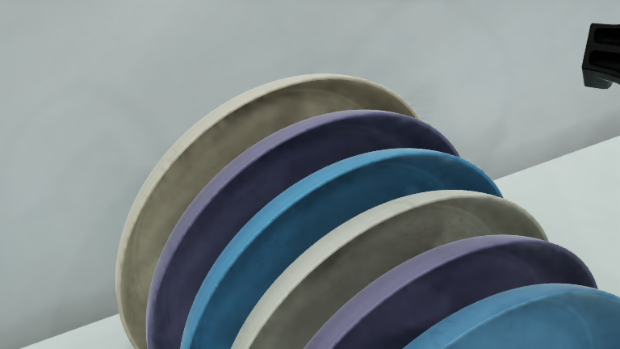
Find the depth of the point at 89,204. Use a full sentence.
The point at 89,204 has a depth from the camera of 73.0 cm.

distance from camera to the point at 398,121? Answer in a sentence.
The distance between the camera and the point at 398,121 comes out to 62.5 cm.

Find the distance between the point at 125,194 and the point at 215,58. Use a full sentence.
The direct distance between the point at 125,194 and the point at 215,58 works out to 10.3 cm.

